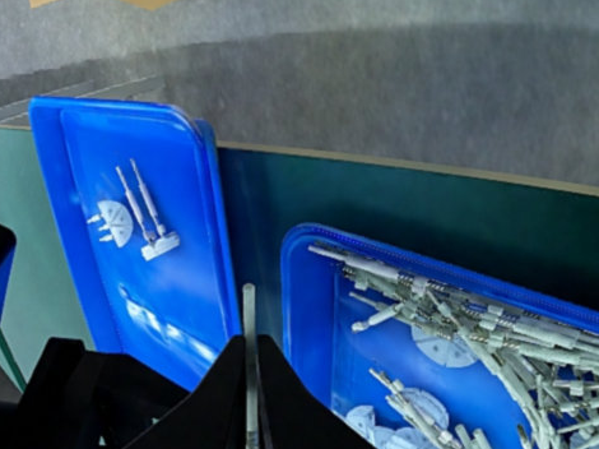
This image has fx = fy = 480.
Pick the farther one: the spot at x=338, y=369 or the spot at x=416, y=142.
spot at x=416, y=142

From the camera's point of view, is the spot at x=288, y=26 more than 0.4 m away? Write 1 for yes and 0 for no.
1

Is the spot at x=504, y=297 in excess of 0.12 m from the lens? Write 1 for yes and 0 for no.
1

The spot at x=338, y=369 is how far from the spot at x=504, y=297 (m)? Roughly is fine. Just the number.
0.15

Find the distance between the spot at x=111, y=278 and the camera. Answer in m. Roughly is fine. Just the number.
0.46

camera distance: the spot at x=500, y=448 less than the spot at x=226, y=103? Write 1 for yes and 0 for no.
1

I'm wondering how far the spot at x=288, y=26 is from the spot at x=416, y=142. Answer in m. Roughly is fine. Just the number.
0.39

